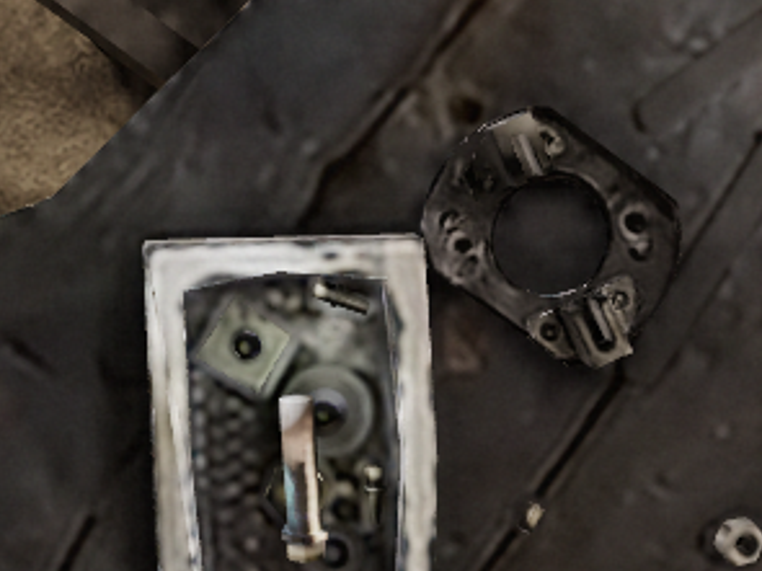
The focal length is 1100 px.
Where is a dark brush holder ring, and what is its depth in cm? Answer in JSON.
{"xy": [605, 311], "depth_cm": 19.0}
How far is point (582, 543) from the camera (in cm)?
20.1
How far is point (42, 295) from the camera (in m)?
0.194
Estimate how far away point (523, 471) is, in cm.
20.0
